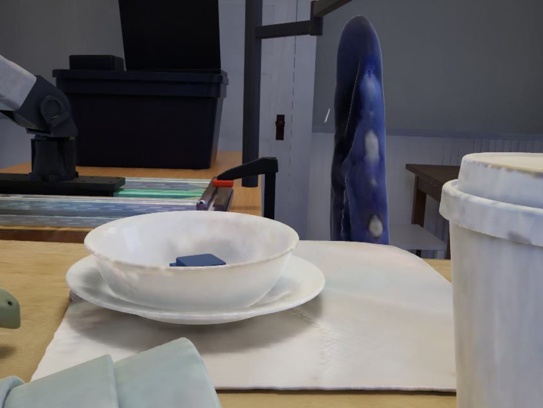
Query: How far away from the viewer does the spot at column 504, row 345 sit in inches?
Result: Estimated at 7 in.
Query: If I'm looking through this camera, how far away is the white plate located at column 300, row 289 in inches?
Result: I'd say 14 in.
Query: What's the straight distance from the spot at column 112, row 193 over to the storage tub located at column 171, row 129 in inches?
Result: Approximately 23 in.
